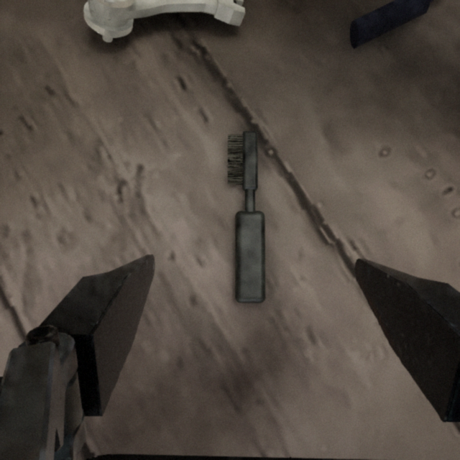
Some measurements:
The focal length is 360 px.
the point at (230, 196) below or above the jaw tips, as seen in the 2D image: above
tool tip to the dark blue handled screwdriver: 185 mm
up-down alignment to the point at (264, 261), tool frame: down by 26 mm
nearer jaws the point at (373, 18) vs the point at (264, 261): the point at (264, 261)
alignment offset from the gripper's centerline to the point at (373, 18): right by 78 mm and up by 107 mm
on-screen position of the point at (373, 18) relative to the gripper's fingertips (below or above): above
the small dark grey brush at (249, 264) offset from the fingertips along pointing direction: 58 mm
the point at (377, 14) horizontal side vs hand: right
